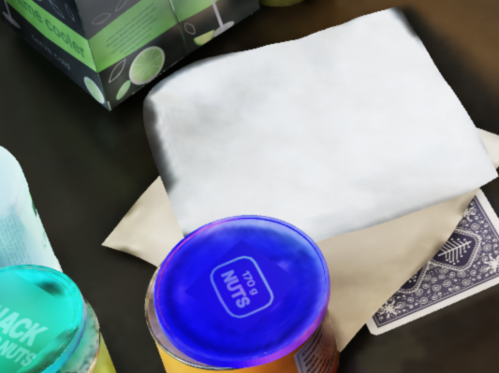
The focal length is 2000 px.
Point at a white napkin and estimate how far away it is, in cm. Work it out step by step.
Position in the image: (268, 115)
Edge pixels: (160, 177), (456, 96)
Span in the image = sqrt((456 - 160)^2 + (177 - 96)^2) = 307 px
Physical span: about 16.8 cm
Depth = focal length * physical span / span in the image = 2000 * 16.8 / 307 = 109.4 cm
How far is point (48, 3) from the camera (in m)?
1.113
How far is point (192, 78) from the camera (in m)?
1.142
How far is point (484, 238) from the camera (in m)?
1.054
